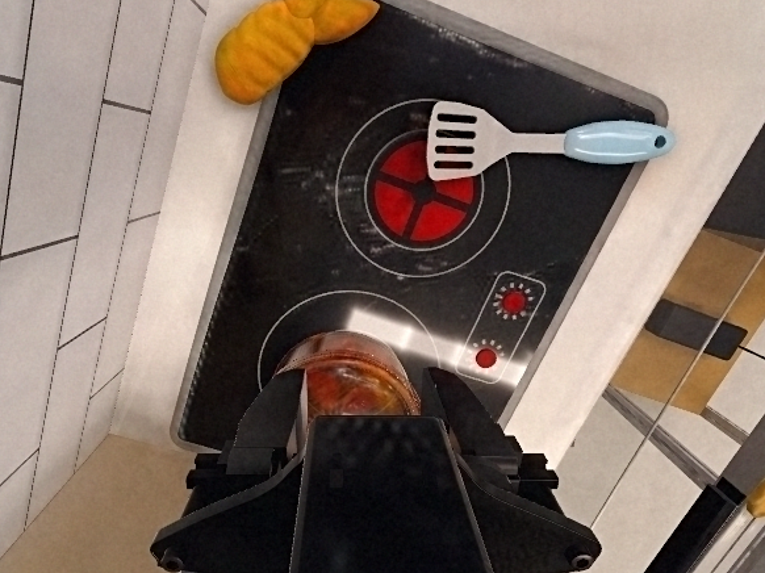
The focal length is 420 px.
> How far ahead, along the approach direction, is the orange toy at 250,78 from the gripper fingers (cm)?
Something like 7.7 cm.
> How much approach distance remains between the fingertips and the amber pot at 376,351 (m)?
0.062 m in the pointing direction.
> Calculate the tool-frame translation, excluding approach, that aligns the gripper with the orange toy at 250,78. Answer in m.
The gripper should go 0.051 m left and 0.117 m up.
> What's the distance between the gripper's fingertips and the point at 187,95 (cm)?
About 16.9 cm from the point at 187,95.
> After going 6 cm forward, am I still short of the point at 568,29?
Yes.
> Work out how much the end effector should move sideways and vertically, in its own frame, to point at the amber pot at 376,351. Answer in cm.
To center the amber pot at 376,351 on the tool axis, the gripper moves 0.9 cm right and 1.6 cm down.
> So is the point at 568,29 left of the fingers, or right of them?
Right for the point at 568,29.
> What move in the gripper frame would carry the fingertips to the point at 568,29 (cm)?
The TCP reaches the point at 568,29 after a tool-frame translation of 10.0 cm right, 14.0 cm up and 9.5 cm forward.
